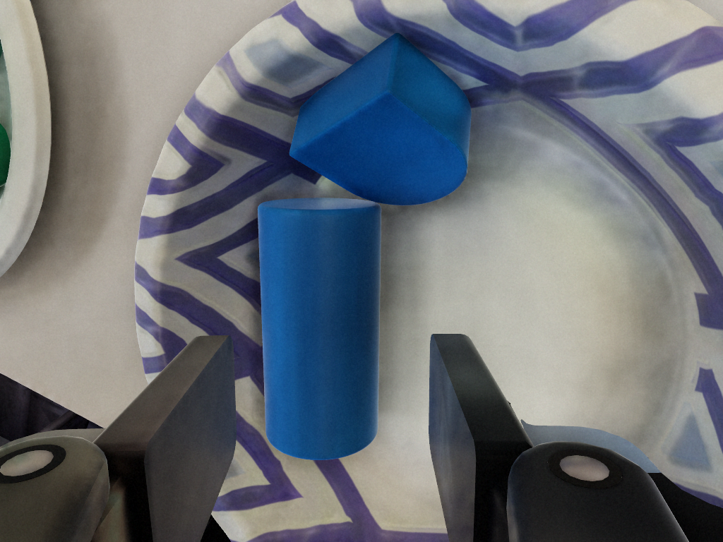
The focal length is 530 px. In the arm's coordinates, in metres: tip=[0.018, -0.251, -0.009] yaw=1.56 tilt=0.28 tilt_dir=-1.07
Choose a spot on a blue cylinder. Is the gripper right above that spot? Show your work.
Blue cylinder: pixel (343, 324)
Spot straight below the gripper: (392, 286)
Offset right in the image ~ -0.006 m
Offset up in the image ~ -0.001 m
Image right, in the arm's axes = (cos(yaw), sin(yaw)) = (cos(1.56), sin(1.56)) = (0.011, 1.000)
Image up, in the arm's axes = (-sin(yaw), cos(yaw)) = (-1.000, 0.011)
Move = offset right * image right + offset up * image up = -0.006 * (0.011, 1.000) + (-0.001) * (-1.000, 0.011) = (0.001, -0.006) m
Goal = tip + move = (0.018, -0.251) + (0.001, -0.006) = (0.019, -0.257) m
Length of the move = sqrt(0.001**2 + (-0.006)**2) = 0.006 m
Lined up (within 0.02 m)? 0.006 < 0.02, so yes
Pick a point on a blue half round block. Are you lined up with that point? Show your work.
Blue half round block: pixel (370, 123)
Spot straight below the gripper: (392, 286)
Offset right in the image ~ 0.001 m
Offset up in the image ~ 0.044 m
Image right, in the arm's axes = (cos(yaw), sin(yaw)) = (cos(1.56), sin(1.56)) = (0.011, 1.000)
Image up, in the arm's axes = (-sin(yaw), cos(yaw)) = (-1.000, 0.011)
Move = offset right * image right + offset up * image up = 0.001 * (0.011, 1.000) + 0.044 * (-1.000, 0.011) = (-0.044, 0.001) m
Goal = tip + move = (0.018, -0.251) + (-0.044, 0.001) = (-0.026, -0.250) m
Length of the move = sqrt((-0.044)**2 + 0.001**2) = 0.044 m
Lined up (within 0.02 m)? 0.044 >= 0.02, so no
